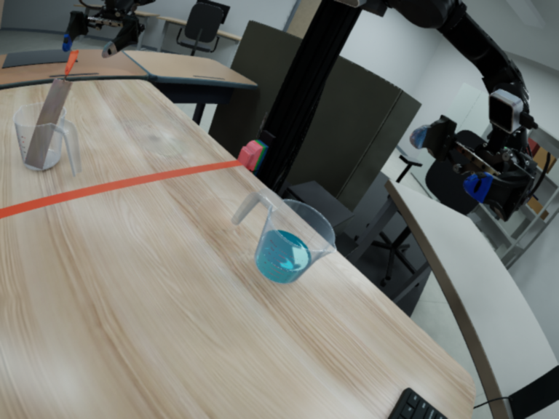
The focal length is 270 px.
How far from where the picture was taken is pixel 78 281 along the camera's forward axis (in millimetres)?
241

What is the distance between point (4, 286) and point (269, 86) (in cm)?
126.4

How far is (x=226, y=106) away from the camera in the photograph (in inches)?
56.62

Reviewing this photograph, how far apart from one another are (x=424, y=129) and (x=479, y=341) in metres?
0.522

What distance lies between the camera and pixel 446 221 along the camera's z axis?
0.942 meters

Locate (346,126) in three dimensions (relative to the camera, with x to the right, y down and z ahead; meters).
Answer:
(0.264, -0.330, 1.028)

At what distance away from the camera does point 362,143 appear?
1.001 meters

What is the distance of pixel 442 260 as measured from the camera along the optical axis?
67.6 cm

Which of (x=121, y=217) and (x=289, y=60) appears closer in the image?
(x=121, y=217)

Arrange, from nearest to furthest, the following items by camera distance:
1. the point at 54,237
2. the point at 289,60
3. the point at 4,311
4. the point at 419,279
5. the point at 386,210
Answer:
the point at 4,311 → the point at 54,237 → the point at 386,210 → the point at 289,60 → the point at 419,279

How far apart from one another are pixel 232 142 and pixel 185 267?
4.049ft

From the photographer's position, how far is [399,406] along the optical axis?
260mm

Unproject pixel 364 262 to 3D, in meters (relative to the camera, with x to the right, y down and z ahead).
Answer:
(0.576, 0.363, 1.772)

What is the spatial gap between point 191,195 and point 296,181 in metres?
0.849

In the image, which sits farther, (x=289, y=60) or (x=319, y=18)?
(x=289, y=60)

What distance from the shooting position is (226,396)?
0.222 m

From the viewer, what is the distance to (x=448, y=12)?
31.6 cm
